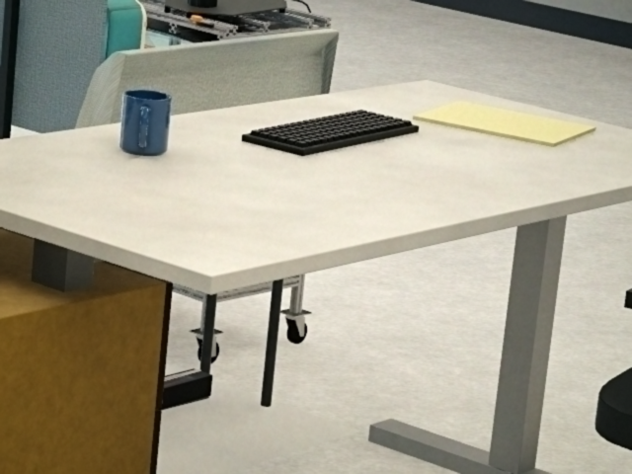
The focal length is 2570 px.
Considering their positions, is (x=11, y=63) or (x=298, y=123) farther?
(x=11, y=63)

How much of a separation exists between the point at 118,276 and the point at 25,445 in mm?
326

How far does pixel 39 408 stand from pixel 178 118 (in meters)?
0.91

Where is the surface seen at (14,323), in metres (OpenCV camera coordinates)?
(-0.431, 0.123, 3.666)

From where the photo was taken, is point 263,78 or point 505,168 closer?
point 505,168

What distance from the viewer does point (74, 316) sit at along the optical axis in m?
3.76

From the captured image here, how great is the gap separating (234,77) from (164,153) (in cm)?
75.1

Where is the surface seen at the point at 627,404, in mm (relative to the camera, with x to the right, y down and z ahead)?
(479, 257, 3945)

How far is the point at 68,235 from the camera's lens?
3682mm

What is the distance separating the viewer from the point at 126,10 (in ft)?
16.11

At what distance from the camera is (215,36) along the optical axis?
5.45m

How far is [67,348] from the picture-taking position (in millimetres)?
3768

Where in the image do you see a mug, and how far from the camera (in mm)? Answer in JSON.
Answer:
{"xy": [145, 116], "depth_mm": 4144}

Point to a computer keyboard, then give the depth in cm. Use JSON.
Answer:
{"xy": [321, 132], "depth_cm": 441.3}

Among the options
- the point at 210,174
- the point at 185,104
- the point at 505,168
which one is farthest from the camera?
the point at 185,104

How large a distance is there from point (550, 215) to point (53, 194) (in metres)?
0.83

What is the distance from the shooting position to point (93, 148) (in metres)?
4.21

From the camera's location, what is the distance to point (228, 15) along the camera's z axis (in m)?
5.39

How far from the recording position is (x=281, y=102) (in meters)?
4.74
